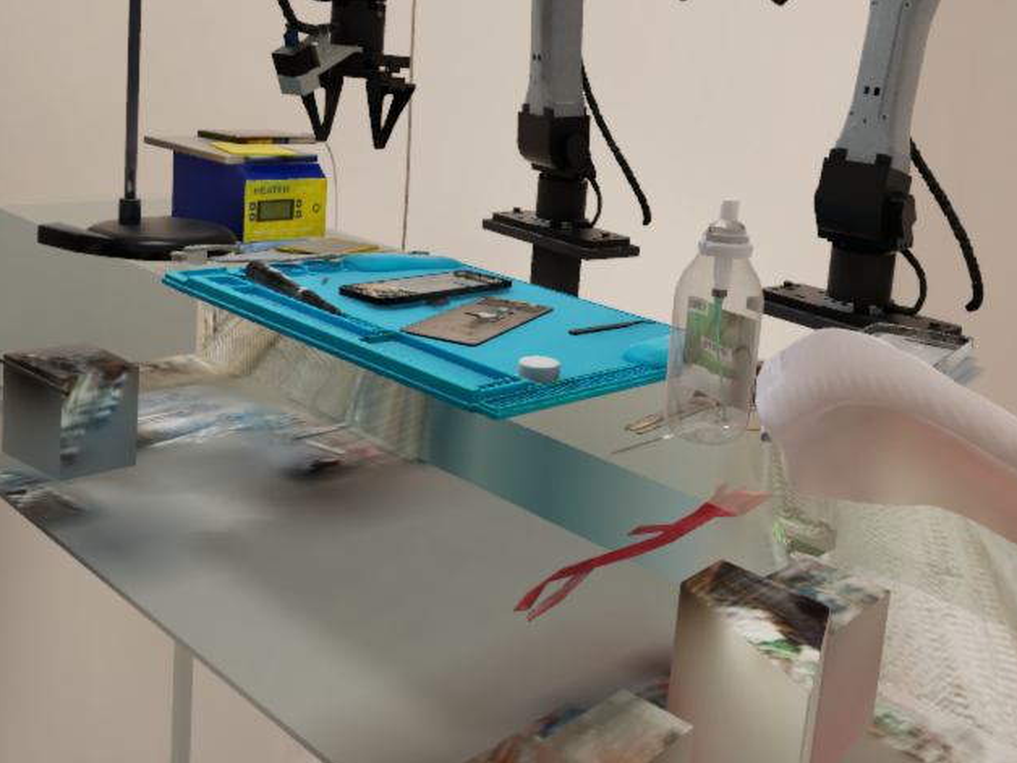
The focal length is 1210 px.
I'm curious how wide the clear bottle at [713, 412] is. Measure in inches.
2.3 in
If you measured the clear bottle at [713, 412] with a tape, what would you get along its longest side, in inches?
4.9 in
